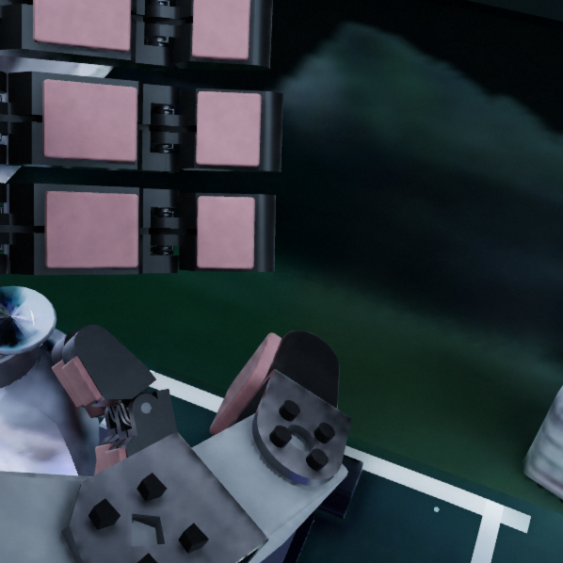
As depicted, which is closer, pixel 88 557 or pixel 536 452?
pixel 88 557

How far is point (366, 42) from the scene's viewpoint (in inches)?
30.30

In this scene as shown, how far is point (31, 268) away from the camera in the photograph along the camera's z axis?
9.74 inches

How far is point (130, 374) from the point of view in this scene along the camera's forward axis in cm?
29.7

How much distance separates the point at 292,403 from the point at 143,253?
124mm

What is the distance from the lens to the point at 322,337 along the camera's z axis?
1.792ft

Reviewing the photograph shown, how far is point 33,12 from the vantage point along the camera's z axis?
24.0 cm

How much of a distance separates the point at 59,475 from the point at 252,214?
0.155m

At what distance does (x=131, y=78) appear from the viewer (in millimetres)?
731

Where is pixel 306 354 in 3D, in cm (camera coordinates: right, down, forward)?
(0.6, 1.7, 18.7)

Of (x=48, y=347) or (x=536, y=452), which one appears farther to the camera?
(x=536, y=452)

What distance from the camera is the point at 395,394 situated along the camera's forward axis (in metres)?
0.517

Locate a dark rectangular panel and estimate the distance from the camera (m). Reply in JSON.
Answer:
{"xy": [304, 534], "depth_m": 0.438}

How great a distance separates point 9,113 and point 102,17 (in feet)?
0.135

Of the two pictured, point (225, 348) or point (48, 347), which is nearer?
point (48, 347)

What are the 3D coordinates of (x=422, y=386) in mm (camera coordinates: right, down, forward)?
(91, 68, 522)

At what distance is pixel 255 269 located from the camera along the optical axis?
0.882 ft

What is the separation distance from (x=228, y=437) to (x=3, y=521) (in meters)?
0.050
